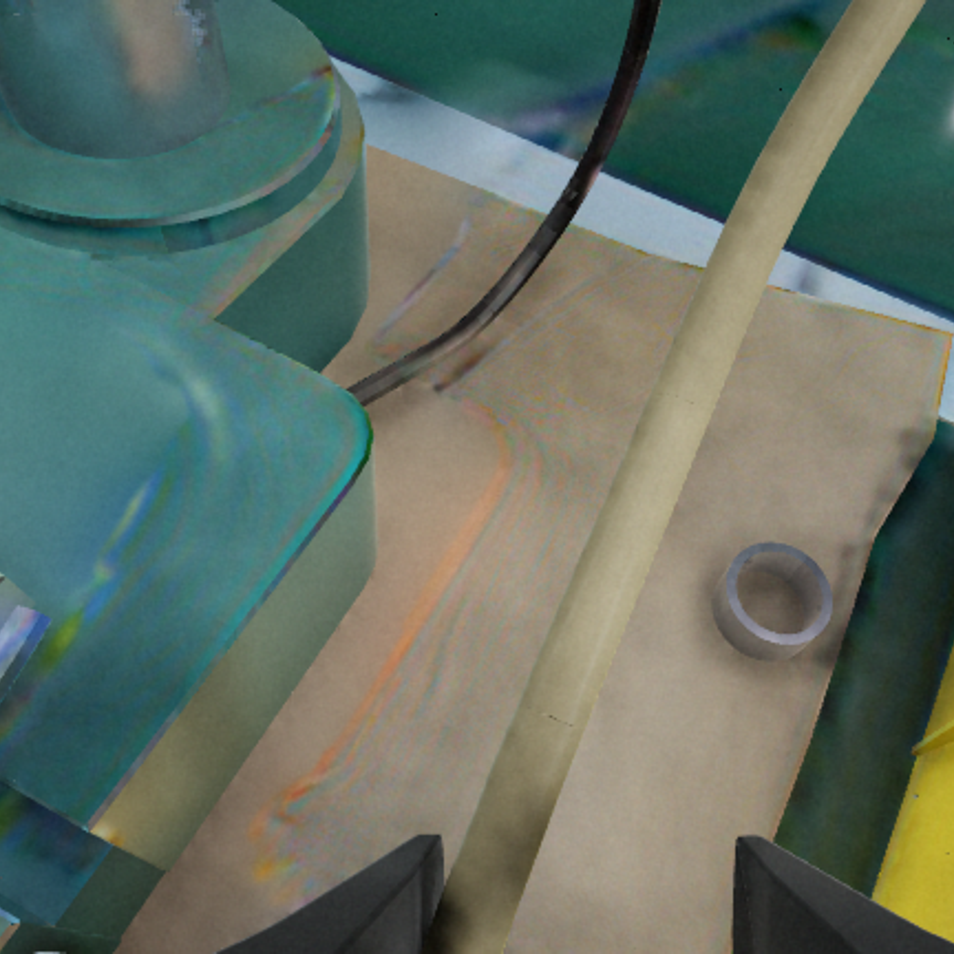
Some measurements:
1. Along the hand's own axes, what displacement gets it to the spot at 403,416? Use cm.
left by 4.3 centimetres, up by 3.8 centimetres and forward by 12.2 centimetres
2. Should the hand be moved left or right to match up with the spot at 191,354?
left
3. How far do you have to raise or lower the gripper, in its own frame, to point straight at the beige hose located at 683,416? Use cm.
up by 5.2 centimetres
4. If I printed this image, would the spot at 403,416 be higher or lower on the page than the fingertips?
higher
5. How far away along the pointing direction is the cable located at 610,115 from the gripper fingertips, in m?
0.120 metres
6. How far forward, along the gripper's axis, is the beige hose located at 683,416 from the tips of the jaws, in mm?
5 millimetres
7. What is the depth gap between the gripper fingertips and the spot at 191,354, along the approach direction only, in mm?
69 millimetres
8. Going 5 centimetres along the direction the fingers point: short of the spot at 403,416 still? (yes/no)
yes
